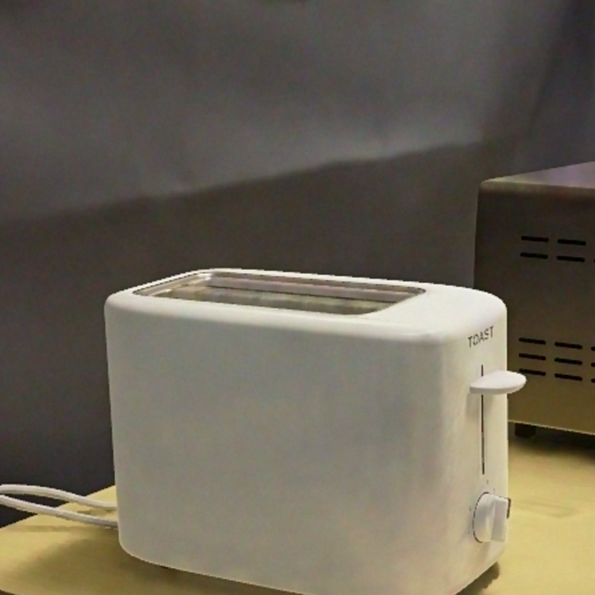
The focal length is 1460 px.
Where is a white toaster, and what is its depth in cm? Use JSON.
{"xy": [360, 467], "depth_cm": 77.7}
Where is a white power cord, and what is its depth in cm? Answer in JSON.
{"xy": [92, 519], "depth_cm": 94.9}
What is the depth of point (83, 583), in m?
0.861
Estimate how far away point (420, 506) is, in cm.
77.9
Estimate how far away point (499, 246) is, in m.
1.081
